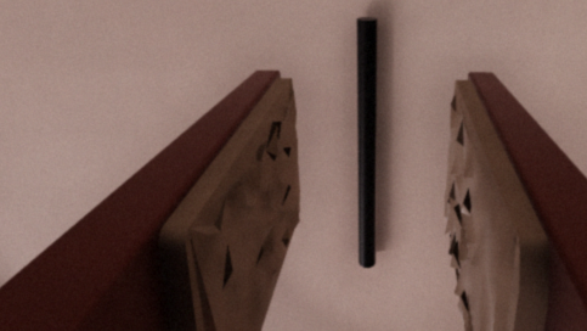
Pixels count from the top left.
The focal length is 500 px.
Looking down from my wrist, is point (11,133) off to my left? Answer yes or no.
yes
Which do the jaws come closer to, the black rod or point (33,100)?
the black rod
Would the gripper still be short of point (11,133) after advancing 5 centimetres in the direction it points? Answer yes or no.
no
